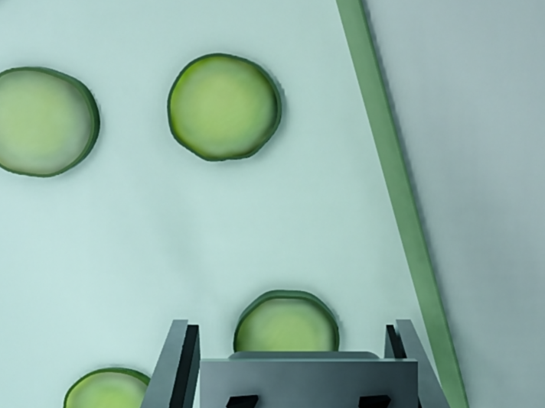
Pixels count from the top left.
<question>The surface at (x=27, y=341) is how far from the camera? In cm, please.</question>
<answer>21.7 cm</answer>
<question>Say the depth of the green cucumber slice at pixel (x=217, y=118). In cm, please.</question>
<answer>19.8 cm</answer>
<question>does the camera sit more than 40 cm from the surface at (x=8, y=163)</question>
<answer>Nope</answer>
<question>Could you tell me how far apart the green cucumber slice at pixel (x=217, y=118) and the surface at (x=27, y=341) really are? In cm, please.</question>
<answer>9.1 cm</answer>
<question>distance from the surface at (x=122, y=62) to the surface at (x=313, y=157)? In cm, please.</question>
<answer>6.0 cm</answer>
